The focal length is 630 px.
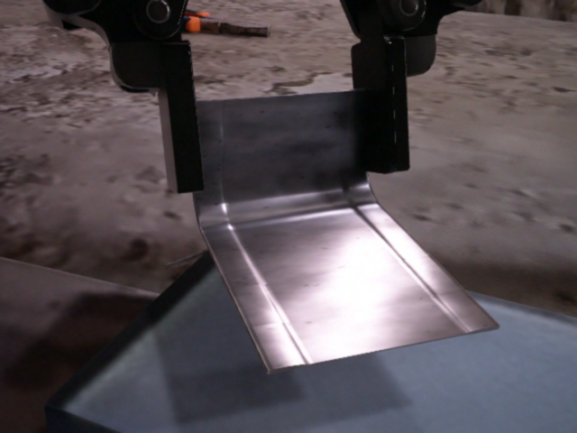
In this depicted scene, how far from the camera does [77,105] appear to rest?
1.506ft

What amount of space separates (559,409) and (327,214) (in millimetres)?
77

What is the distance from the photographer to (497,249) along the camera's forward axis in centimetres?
30.2

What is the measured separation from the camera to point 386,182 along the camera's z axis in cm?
36.4

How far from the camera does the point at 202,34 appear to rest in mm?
672

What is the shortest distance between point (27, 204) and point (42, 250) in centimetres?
4.9

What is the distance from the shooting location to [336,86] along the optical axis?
52.6cm

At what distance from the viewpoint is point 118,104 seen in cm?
46.6

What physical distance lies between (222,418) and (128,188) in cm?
22.1

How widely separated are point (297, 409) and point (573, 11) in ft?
4.96

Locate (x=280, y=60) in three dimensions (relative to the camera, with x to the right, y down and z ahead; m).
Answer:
(-0.007, -0.146, 0.590)

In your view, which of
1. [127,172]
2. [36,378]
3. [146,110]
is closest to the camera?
[36,378]

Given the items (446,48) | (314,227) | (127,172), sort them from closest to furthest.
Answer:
(314,227), (127,172), (446,48)

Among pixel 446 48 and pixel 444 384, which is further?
pixel 446 48

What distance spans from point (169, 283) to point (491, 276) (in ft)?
0.47

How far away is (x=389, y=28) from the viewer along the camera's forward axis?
0.566ft

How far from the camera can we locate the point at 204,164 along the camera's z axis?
0.561 feet

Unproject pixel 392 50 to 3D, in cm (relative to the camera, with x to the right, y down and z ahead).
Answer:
(2.8, -4.5, 17.1)

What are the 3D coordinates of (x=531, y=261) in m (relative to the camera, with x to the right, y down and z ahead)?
(0.113, 0.021, 0.294)

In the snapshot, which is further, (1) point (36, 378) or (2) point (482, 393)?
(1) point (36, 378)

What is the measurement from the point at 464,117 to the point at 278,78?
0.16 m

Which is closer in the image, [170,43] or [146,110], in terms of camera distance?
[170,43]

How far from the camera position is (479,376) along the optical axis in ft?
0.53
